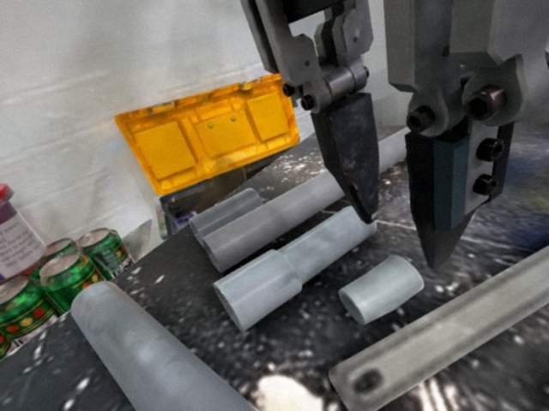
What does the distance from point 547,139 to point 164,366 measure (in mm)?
353

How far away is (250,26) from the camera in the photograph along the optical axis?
9.0cm

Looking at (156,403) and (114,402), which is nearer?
(156,403)

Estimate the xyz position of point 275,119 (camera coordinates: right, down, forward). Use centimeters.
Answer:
(0.3, -20.0, 59.4)

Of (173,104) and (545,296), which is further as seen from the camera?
(173,104)

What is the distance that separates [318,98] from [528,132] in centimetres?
29.9

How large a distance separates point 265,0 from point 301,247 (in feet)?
0.368

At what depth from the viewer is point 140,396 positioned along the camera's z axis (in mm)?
96

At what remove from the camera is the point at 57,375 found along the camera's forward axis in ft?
0.445

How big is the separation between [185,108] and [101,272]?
1.127 ft

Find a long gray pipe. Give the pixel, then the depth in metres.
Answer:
[265, 223], 0.178 metres

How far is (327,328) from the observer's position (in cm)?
12.7

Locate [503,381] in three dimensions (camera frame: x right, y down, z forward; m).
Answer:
(0.086, 0.066, 0.096)

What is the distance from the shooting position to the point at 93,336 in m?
0.125

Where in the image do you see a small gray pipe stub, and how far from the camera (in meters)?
(369, 300), 0.118 meters

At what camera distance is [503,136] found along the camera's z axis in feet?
0.201

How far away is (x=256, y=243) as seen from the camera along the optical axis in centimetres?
17.5

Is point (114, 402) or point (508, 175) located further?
point (508, 175)

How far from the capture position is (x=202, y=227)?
0.193 meters
